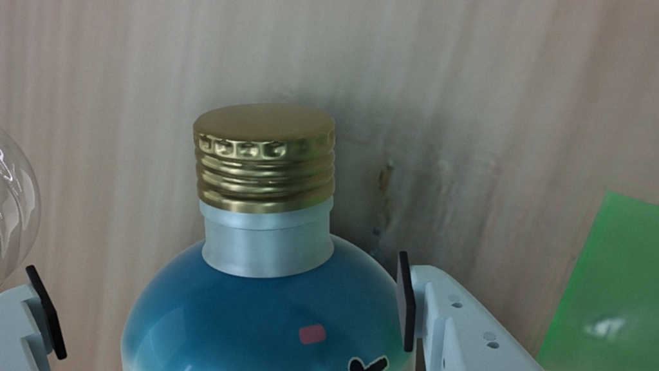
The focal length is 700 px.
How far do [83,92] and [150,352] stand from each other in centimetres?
8.7

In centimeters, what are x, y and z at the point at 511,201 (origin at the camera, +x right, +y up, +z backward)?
(4.3, -0.4, -16.4)

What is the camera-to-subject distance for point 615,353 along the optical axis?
0.552 feet

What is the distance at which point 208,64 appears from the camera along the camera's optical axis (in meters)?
0.177

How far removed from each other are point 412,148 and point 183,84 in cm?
6.2

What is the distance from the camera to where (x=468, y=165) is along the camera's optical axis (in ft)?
0.540

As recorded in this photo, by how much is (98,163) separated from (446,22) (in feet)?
0.343

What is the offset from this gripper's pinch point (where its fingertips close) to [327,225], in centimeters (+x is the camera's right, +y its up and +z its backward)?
(0.2, 0.7, -2.2)

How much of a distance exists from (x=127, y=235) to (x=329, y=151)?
89 mm

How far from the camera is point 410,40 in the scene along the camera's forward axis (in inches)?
6.28

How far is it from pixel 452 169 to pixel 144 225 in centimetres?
8.9

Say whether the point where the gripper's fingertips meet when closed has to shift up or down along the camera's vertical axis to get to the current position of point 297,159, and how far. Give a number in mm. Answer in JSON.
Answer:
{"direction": "up", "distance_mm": 20}

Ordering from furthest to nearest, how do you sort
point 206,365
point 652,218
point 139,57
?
point 139,57 → point 652,218 → point 206,365

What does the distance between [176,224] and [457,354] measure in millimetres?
118

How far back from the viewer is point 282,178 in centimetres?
13.1

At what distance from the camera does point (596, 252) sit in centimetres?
16.2

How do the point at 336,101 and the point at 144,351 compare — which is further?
the point at 336,101

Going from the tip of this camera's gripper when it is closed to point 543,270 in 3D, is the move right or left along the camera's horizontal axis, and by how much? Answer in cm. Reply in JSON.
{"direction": "right", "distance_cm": 5.4}

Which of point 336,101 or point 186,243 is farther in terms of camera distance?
point 186,243

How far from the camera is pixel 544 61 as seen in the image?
152mm

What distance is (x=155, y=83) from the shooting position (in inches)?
7.21

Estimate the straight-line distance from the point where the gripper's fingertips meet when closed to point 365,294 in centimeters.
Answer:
2.3

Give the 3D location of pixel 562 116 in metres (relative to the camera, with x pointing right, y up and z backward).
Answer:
(0.052, 0.015, -0.155)

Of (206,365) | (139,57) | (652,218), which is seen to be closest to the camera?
(206,365)

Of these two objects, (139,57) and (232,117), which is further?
(139,57)

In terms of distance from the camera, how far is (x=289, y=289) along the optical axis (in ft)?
0.444

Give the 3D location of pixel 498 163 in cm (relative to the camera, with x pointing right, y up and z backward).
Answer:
(3.9, 0.5, -16.2)
